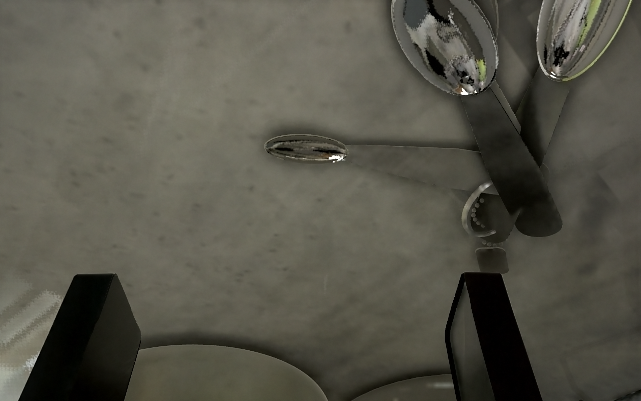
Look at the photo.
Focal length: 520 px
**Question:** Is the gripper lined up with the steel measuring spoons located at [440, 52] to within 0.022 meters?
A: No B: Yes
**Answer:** A

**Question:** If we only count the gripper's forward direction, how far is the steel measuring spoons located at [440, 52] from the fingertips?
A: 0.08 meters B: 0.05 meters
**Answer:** A

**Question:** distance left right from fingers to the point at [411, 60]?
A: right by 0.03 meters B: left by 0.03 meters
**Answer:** A

